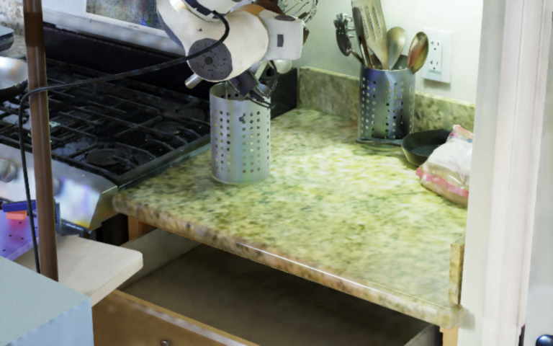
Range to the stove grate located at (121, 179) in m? 2.51
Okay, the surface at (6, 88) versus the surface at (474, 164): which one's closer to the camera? surface at (474, 164)
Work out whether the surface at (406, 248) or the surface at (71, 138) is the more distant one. surface at (71, 138)
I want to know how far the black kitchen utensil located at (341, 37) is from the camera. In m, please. 2.67
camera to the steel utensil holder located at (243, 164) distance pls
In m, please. 2.63
